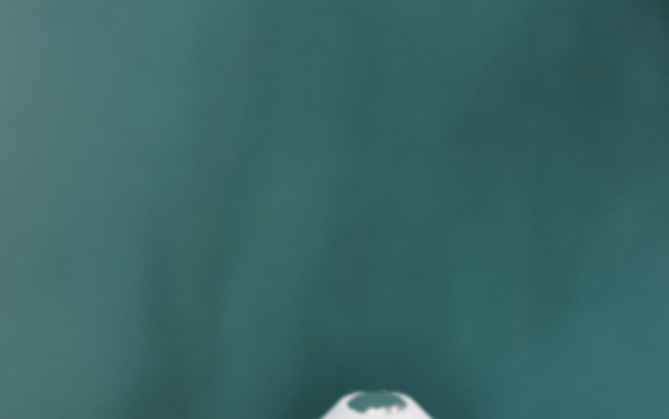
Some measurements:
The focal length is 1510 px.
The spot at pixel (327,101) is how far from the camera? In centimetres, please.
22.7 cm
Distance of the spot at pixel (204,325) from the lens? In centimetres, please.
22.9 cm
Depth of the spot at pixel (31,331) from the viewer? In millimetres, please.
222 mm
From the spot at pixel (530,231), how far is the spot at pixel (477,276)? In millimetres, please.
11 mm
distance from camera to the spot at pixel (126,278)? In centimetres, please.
22.4 cm
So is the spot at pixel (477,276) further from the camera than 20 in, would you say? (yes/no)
no
